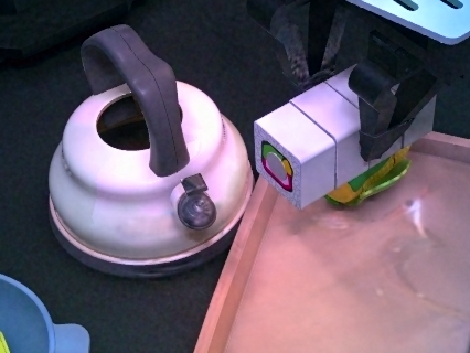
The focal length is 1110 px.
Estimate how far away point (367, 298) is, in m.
0.617
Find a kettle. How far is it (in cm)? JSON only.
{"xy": [141, 164], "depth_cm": 61.8}
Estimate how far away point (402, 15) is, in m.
0.458
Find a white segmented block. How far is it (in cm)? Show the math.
Position in the image: (338, 107)
Edges: (314, 87), (359, 174)
Apparent size = sqrt((359 - 314)^2 + (174 - 87)^2) = 98 px
Physical size ≈ 5.0 cm
Depth = focal length * physical size / apparent size = 1110 * 5.0 / 98 = 56.6 cm
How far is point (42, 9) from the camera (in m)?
0.789
